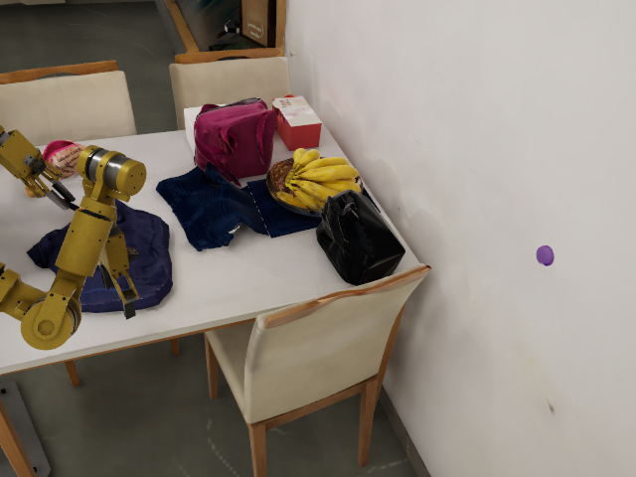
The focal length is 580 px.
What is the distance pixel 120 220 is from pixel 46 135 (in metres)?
0.607

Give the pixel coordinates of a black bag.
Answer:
(350, 239)

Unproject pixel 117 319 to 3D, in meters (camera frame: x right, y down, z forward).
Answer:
(-0.484, 0.196, 1.403)

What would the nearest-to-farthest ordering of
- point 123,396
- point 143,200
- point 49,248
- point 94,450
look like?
point 49,248
point 143,200
point 94,450
point 123,396

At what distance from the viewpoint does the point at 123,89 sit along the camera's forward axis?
2015mm

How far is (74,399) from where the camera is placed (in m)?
2.122

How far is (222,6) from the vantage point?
2938 millimetres

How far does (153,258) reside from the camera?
1516 millimetres

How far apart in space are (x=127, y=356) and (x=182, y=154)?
868 millimetres

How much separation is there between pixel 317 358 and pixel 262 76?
115.0cm

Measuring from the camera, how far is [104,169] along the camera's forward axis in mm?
999

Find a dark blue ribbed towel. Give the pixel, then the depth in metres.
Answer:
(195,196), 1.724 metres

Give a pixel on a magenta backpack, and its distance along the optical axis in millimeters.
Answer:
(227, 126), 1727 millimeters

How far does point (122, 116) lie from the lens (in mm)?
2043

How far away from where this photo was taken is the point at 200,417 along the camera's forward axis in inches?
83.12

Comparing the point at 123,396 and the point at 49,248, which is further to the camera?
the point at 123,396

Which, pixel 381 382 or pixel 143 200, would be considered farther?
pixel 381 382

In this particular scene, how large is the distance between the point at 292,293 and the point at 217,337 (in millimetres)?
400

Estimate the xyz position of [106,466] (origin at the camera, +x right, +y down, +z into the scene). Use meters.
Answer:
(-0.708, 0.765, 1.947)

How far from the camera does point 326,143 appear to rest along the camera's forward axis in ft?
6.818
